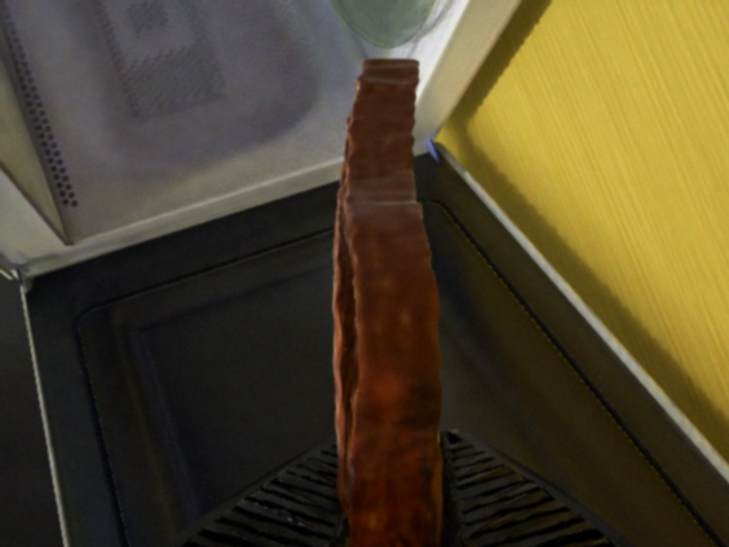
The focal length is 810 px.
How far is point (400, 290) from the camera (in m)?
0.131
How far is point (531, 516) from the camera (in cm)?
12.5
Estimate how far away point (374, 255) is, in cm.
13.5
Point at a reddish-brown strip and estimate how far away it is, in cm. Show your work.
Location: (392, 352)
Endpoints: (334, 340), (437, 339)
Apparent size = sqrt((437 - 334)**2 + (340 - 339)**2) = 103 px
Actual size ~ 1.7 cm
Distance from the camera = focal length * actual size / apparent size = 810 * 1.7 / 103 = 13.4 cm
